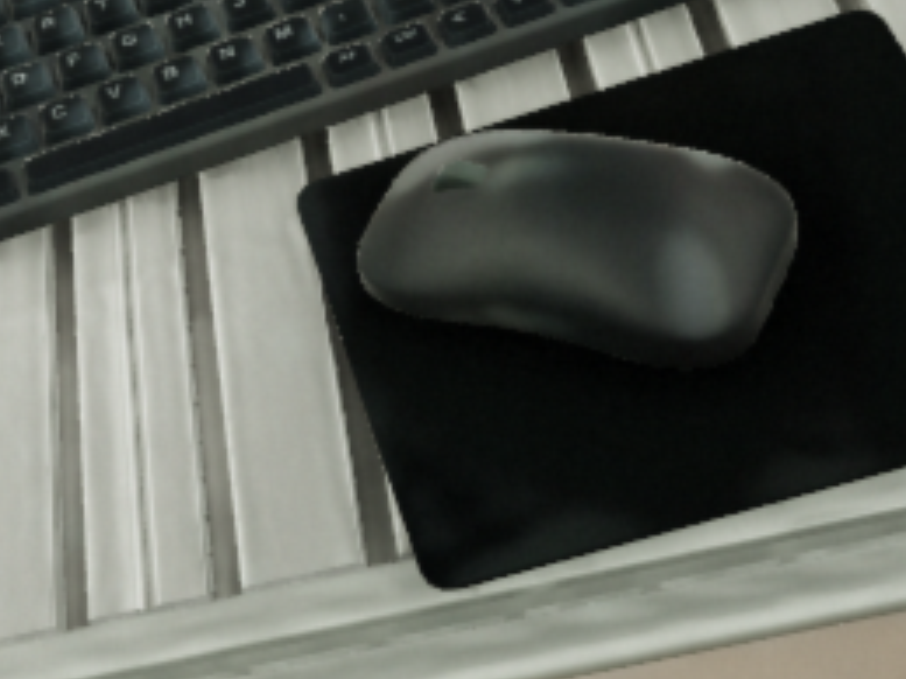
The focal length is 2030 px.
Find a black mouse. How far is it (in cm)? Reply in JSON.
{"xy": [655, 232], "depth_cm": 50.1}
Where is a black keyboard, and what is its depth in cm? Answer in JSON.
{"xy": [267, 57], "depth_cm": 61.5}
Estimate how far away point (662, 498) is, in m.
0.490
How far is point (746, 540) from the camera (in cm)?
48.0
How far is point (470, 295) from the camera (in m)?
0.524
